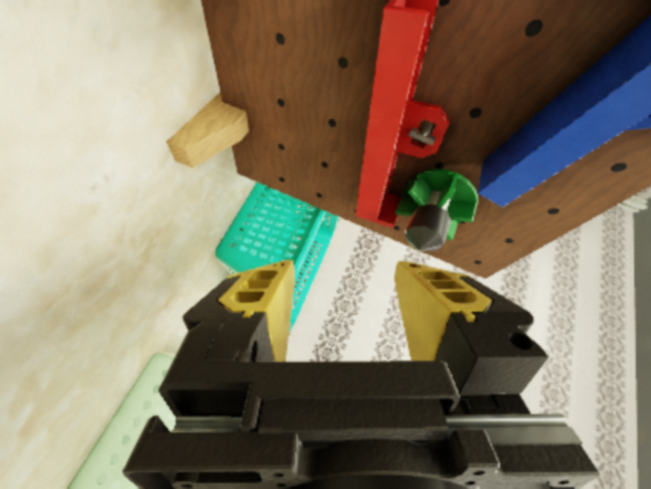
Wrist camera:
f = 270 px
The depth at the grey peg is 6.7 in.
To be in line with the red elongated bar at (399, 118), the fingertips should slide 1.0 in right.
The arm's lateral step to align the jaws with the grey peg is 2.2 in right.
To line the gripper up with the point at (379, 95), it needs to move 0.6 in right.
Aligning the TCP with the point at (579, 97) requires a shift to the right.
